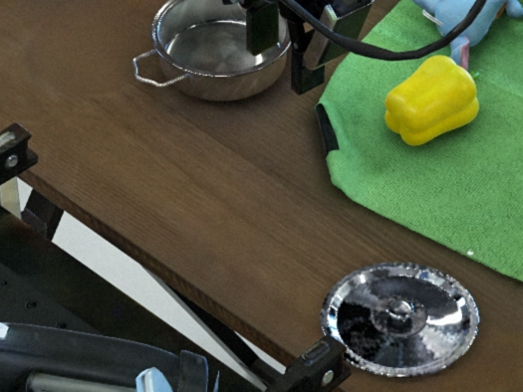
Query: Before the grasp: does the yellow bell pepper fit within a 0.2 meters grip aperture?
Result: yes
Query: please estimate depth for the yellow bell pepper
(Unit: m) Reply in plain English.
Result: Estimated at 1.78 meters.
